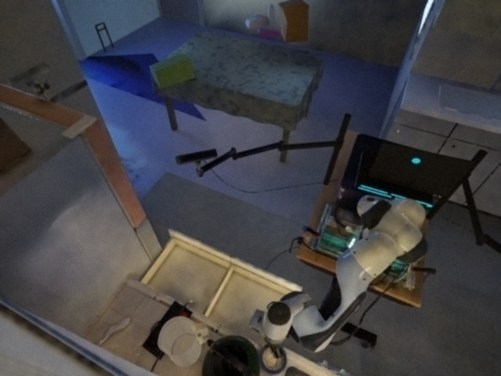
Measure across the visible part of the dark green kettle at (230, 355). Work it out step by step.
Actual size: about 19.9 cm
Edges: (205, 355), (259, 355)
Apparent size = 259 - 205 = 54 px
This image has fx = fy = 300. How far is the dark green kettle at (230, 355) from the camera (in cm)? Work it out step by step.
Depth = focal length * actual size / apparent size = 300 * 19.9 / 54 = 110.6 cm
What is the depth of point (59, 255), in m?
0.97
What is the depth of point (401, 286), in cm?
142.6
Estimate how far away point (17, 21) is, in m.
1.44
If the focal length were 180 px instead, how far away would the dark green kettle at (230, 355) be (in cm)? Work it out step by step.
Depth = focal length * actual size / apparent size = 180 * 19.9 / 54 = 66.3 cm
